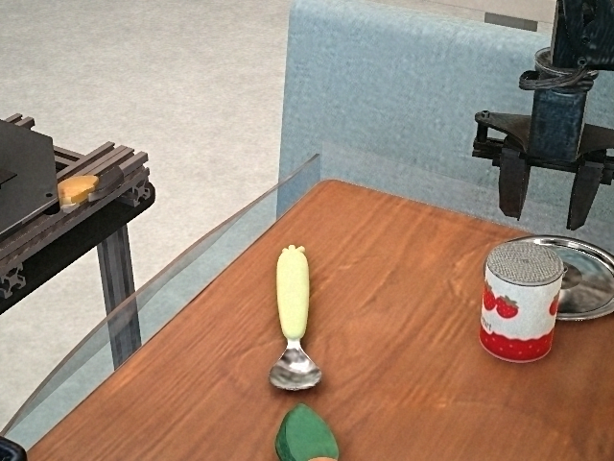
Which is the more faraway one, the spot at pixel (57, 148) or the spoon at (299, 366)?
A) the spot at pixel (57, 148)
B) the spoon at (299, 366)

A

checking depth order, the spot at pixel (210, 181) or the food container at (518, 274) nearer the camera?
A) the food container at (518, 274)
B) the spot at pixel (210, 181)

A

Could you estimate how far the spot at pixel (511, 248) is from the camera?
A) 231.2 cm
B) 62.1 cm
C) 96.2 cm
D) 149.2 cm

B

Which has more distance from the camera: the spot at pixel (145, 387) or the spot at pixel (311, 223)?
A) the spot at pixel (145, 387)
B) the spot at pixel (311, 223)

B

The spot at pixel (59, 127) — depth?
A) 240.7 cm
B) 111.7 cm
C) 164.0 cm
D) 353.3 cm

A

